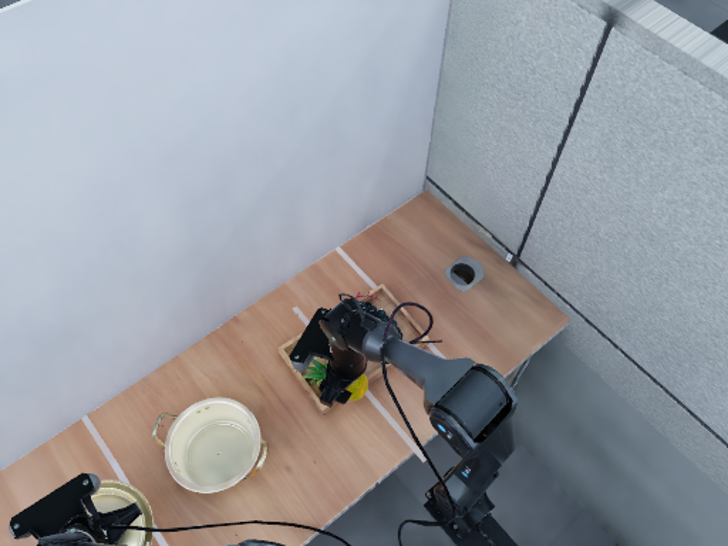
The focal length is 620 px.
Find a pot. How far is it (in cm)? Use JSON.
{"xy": [198, 454], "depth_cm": 114.3}
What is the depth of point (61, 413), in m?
1.12
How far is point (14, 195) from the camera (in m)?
0.74
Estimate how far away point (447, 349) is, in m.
1.26
